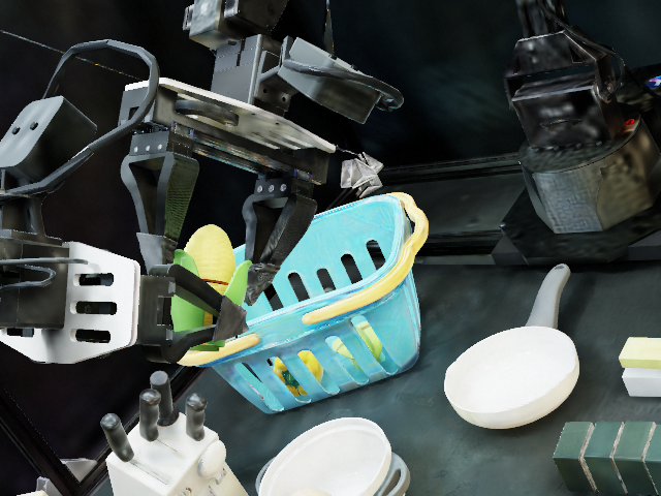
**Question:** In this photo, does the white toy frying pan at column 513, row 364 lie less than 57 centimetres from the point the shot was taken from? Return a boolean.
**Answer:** false

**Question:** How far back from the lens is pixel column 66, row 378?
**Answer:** around 100.5 centimetres

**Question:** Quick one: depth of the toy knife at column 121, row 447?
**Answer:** around 74.7 centimetres

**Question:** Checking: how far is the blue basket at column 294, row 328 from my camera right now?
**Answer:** around 85.6 centimetres

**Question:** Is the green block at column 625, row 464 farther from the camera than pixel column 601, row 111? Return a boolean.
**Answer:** false

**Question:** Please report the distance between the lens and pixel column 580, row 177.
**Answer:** around 88.5 centimetres

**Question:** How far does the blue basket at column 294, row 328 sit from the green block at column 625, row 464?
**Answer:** around 32.3 centimetres

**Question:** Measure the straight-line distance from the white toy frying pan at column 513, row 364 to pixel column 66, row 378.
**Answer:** around 47.7 centimetres

